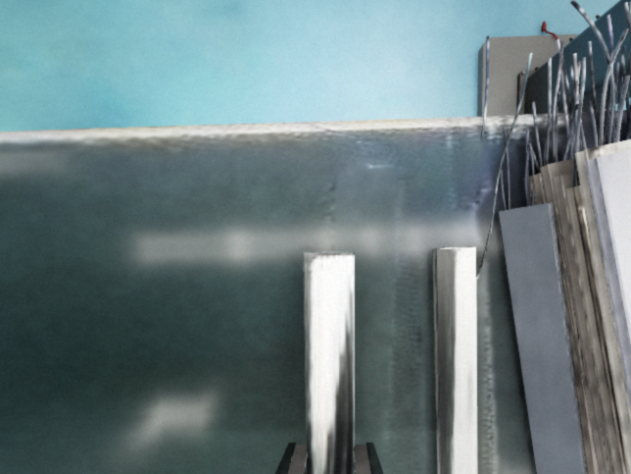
Where do I need to move, side to side and up and down, to be pointing at the shiny bar at (461, 370) in centimetres?
Answer: right by 8.8 / up by 4.4
Looking down the gripper's axis, how far ahead of the tips is the shiny bar at (461, 370) in centimetres? Just the number.
Answer: 2.2
